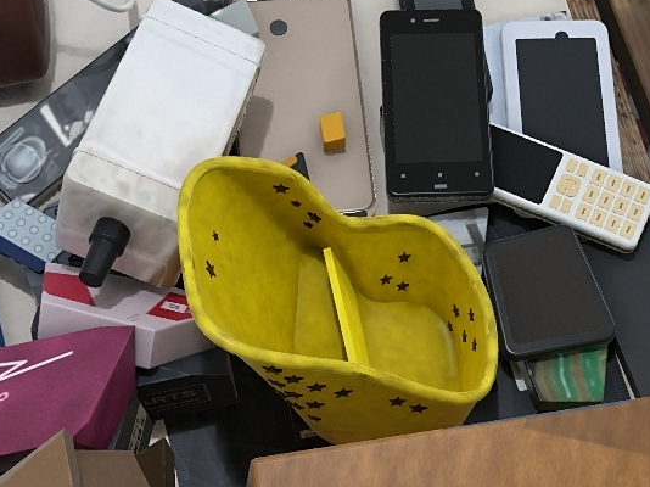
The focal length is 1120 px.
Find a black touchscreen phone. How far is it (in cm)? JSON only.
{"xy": [420, 50], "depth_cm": 66.2}
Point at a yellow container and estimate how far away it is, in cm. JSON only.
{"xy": [320, 302], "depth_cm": 60.9}
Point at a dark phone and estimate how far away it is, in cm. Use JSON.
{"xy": [552, 297], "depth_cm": 62.5}
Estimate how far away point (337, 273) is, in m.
0.59
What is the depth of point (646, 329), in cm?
63.7
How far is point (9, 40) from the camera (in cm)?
64.1
